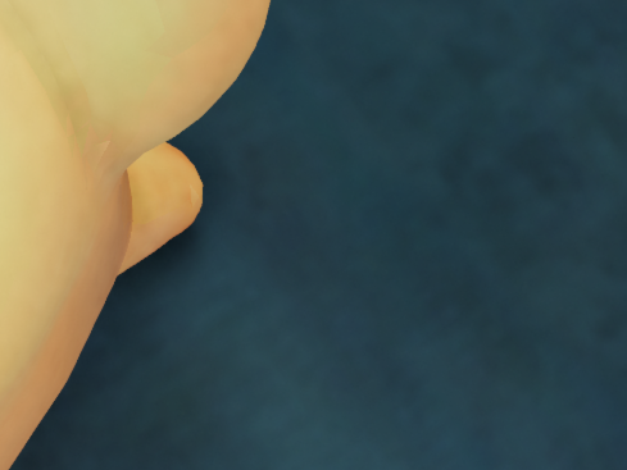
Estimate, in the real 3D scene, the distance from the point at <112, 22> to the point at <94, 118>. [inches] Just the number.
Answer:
0.4
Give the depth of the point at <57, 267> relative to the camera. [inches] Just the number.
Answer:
4.7
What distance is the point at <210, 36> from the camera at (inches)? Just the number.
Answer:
4.5
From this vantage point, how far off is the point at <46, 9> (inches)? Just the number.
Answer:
4.6
